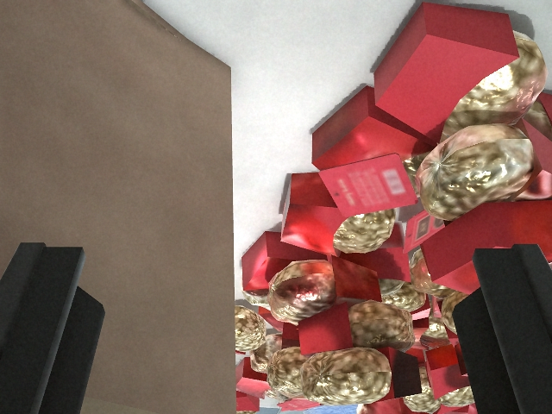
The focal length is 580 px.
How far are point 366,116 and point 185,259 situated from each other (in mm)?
159

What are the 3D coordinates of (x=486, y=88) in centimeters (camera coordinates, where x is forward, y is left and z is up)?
(32.6, -11.8, 6.6)

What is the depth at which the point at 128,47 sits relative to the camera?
0.290 metres

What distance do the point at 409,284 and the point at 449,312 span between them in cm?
5.6

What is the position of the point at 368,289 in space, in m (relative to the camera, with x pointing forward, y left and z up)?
(0.488, -0.078, -0.069)

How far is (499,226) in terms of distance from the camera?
33.7cm

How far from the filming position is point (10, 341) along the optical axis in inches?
3.81

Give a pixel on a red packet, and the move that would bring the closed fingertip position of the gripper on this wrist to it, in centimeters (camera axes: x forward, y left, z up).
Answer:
[319, 291], offset (33.5, -3.4, -6.0)

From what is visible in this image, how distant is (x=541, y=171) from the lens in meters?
0.324

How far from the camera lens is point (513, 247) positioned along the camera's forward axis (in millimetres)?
112

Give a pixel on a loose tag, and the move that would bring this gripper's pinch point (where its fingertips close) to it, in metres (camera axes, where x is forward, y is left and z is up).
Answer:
[366,194], offset (0.277, -0.063, 0.015)

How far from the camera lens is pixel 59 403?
10.5cm

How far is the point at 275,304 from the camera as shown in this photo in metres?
0.482

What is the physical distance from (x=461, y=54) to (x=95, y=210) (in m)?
0.206

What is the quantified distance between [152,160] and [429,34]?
0.519 ft

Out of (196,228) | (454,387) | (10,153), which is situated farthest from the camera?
(454,387)

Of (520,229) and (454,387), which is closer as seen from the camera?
(520,229)

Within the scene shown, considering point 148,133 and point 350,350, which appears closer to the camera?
point 148,133

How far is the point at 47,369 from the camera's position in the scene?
9.5 cm
